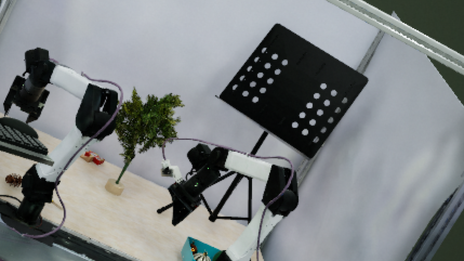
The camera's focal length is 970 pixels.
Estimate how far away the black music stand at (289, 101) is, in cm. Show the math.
Physical size ≈ 39.2 cm
Endpoints: (242, 67), (331, 132)
Apparent size = √((331 − 242)² + (132 − 67)²) = 110 px
Distance from the camera = focal length × physical size / apparent size = 970 × 39.2 / 110 = 345.7 cm
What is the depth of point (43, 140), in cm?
337.2
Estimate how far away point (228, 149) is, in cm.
287.7
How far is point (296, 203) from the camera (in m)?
2.778
